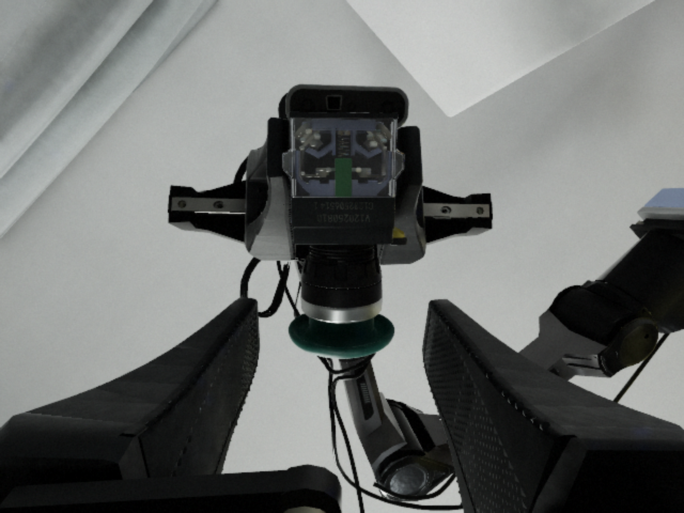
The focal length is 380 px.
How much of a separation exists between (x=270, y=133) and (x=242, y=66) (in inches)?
28.13

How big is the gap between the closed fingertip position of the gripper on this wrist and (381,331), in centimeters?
2.1

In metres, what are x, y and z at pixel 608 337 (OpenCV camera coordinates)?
(0.288, 0.087, 0.407)

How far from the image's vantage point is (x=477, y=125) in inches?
30.28

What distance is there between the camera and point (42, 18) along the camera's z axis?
1.589 feet

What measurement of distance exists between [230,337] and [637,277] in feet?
1.57

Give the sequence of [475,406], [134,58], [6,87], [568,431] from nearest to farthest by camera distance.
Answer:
[568,431]
[475,406]
[6,87]
[134,58]

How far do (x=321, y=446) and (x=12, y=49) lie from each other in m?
0.89

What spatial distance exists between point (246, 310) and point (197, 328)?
0.77 metres

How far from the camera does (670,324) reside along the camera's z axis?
1.390ft

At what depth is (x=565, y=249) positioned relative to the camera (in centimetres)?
82.4

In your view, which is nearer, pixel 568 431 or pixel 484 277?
pixel 568 431

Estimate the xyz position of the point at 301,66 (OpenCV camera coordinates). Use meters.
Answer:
(-0.078, -0.369, 0.732)

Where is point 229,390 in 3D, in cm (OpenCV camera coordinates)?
(-2.9, 3.4, 9.5)

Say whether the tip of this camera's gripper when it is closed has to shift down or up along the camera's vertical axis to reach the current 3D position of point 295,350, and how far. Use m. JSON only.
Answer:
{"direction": "down", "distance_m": 0.185}

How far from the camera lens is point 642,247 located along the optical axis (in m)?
0.43

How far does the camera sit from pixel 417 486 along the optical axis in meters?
0.40

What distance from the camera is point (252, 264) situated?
235 millimetres

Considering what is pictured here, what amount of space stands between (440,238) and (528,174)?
0.70 metres

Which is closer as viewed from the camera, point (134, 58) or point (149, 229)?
point (134, 58)

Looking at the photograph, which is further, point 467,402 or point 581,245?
point 581,245

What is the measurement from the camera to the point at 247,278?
0.769 ft

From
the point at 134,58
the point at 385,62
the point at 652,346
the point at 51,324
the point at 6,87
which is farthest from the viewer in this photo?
the point at 51,324

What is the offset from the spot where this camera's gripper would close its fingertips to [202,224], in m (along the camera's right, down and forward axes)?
(-0.072, -0.037, 0.071)

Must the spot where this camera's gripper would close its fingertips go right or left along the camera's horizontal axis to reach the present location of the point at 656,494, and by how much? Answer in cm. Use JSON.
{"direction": "right", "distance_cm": 4.4}

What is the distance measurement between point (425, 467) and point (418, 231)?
0.33m

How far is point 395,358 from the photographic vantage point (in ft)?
2.77
